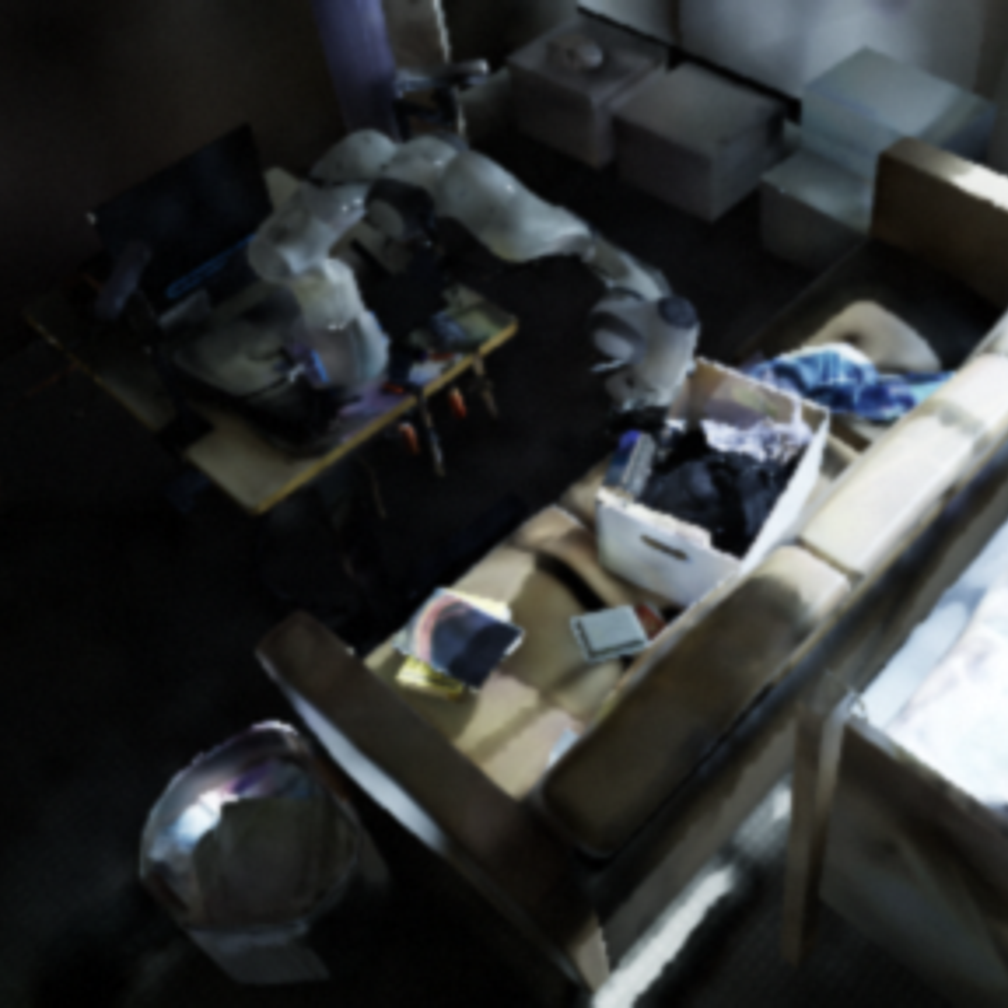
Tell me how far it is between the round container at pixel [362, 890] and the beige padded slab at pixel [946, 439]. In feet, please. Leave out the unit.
4.5
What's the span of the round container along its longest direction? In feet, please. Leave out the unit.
1.7
